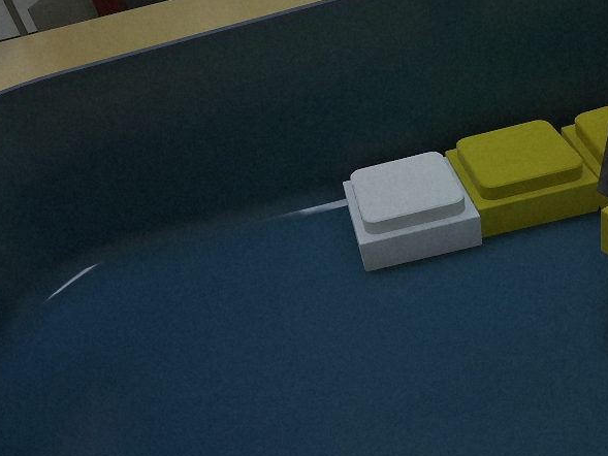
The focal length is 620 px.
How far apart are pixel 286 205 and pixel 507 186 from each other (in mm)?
67

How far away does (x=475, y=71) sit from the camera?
0.181 metres

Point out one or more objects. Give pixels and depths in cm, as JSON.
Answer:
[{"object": "white brick", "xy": [389, 231], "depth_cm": 15.9}, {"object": "yellow brick", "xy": [497, 173], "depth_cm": 16.1}]

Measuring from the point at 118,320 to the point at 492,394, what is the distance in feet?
0.333

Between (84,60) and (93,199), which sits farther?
(84,60)

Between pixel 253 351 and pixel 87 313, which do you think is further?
pixel 87 313

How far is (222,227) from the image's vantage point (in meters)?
0.194

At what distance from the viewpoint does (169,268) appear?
0.610ft

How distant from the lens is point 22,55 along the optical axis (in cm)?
45.9

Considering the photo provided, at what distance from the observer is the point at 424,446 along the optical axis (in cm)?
11.8

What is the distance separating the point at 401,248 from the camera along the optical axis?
160 millimetres

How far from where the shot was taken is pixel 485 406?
12.2 cm

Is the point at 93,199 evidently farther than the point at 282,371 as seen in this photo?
Yes

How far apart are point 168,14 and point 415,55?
32.2 centimetres

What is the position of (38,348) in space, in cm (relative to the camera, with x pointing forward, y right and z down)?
(17.0, -7.3, 3.3)

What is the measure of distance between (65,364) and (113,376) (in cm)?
1.7

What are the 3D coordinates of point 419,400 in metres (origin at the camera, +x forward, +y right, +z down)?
(0.127, 0.024, 0.035)

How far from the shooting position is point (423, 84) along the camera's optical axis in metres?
0.182
